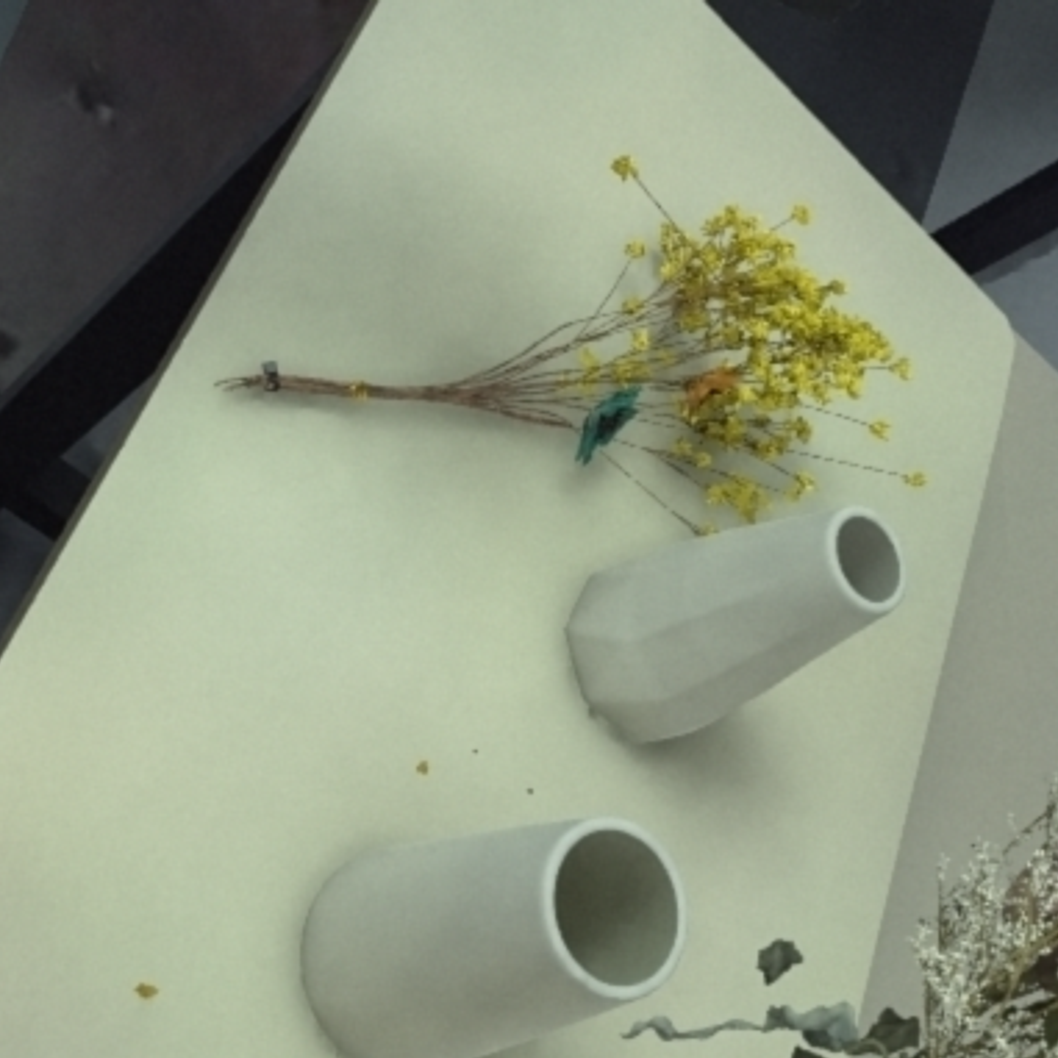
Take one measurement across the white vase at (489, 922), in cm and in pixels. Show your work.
Physical size ~ 6.9 cm
Endpoints: (460, 835), (528, 1040)
Size in the image = sqrt((528 - 460)**2 + (1040 - 835)**2) = 216 px
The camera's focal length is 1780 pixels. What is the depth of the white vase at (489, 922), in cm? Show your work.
Depth = focal length * physical size / size in the image = 1780 * 6.9 / 216 = 56.9 cm
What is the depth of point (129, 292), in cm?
104.8
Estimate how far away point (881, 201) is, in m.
0.928
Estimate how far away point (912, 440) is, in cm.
89.3
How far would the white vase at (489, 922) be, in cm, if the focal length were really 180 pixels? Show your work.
Depth = focal length * physical size / size in the image = 180 * 6.9 / 216 = 5.8 cm
